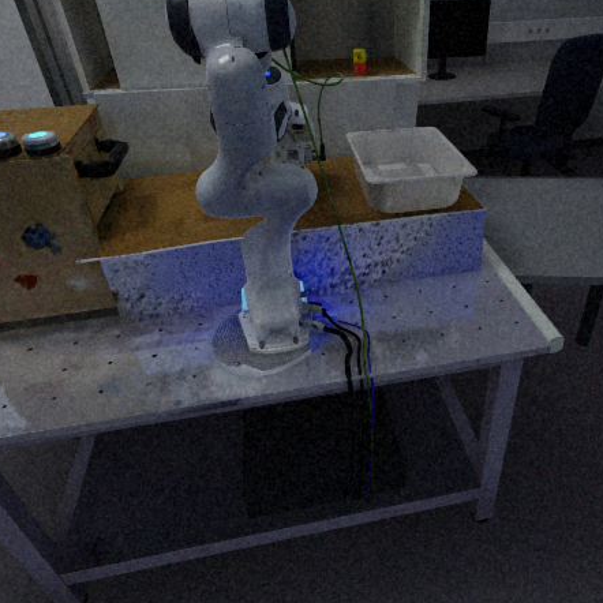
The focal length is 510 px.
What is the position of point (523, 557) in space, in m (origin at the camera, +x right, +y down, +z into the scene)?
(0.704, 0.812, 1.524)

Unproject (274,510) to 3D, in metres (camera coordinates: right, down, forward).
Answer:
(-0.068, 0.617, 1.531)

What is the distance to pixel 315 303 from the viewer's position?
4.242 feet

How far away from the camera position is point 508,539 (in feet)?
5.176

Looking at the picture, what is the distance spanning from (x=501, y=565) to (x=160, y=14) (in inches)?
74.08

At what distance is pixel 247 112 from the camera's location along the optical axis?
940mm

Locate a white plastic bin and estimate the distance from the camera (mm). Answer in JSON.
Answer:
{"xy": [396, 156], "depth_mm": 1637}

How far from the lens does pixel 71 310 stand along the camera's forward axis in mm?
1410

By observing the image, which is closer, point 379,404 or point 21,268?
point 21,268

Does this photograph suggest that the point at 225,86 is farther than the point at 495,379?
No

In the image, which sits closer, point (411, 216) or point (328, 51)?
point (411, 216)

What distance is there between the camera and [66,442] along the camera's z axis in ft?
7.189

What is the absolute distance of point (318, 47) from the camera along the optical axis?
72.95 inches

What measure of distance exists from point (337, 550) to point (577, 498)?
2.772 ft

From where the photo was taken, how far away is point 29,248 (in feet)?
4.290

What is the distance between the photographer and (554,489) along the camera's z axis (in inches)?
66.59

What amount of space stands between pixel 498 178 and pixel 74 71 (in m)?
1.454

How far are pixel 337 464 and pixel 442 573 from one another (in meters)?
0.479
